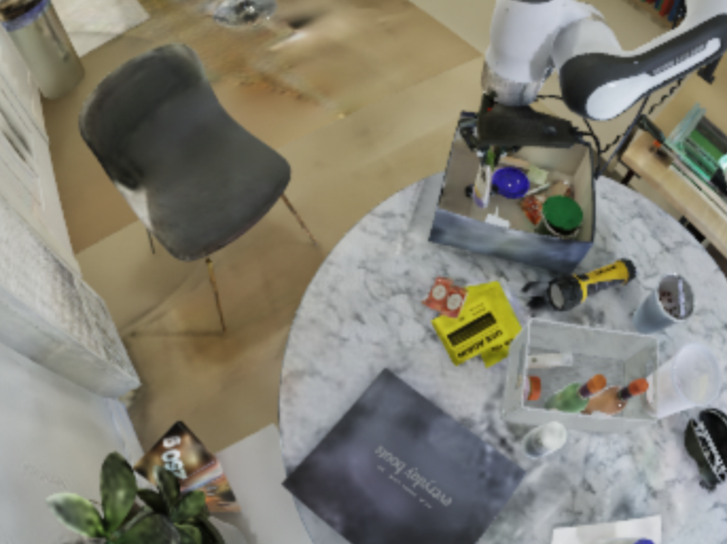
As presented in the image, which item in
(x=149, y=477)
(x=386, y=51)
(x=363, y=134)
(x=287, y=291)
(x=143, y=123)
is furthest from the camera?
(x=386, y=51)

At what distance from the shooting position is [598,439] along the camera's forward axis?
30.36 inches

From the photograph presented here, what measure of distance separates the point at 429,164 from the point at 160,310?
1235 mm

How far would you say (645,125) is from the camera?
987mm

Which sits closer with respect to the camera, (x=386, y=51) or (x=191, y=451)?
(x=191, y=451)

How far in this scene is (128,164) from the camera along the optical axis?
4.264 ft

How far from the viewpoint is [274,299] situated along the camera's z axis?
5.522 feet

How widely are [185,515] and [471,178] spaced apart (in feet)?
2.814

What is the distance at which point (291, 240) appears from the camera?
1794 millimetres

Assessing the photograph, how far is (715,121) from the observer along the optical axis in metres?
1.055

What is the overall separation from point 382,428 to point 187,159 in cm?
106.4

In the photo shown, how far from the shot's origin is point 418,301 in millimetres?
898

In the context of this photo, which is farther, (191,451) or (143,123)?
(143,123)

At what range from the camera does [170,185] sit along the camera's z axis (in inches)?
53.16

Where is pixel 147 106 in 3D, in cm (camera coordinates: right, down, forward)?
(-65.5, -49.6, 127.9)

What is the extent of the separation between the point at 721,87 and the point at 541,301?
3.301 feet

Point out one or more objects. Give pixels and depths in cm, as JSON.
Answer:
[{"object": "dark grey flat box", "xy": [386, 443], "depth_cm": 74.6}, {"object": "chair", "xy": [196, 183], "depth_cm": 134.9}]

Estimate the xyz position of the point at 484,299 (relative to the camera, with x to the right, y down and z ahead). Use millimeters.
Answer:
(232, 55, 897)
